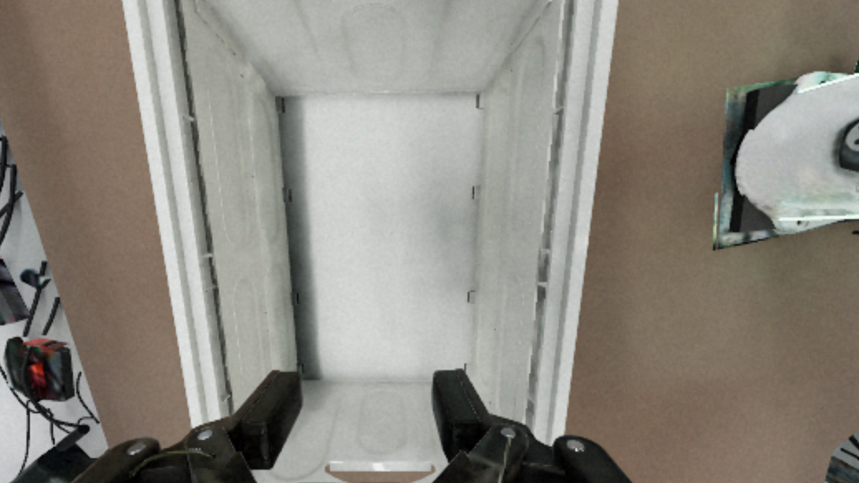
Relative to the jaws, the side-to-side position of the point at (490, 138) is 13 cm to the right.
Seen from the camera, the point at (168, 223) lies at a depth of 21 cm.
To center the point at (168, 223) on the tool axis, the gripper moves 13 cm to the left and 9 cm up.
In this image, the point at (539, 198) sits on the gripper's right.
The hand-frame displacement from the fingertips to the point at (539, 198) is 12 cm to the right, 10 cm up and 8 cm forward.
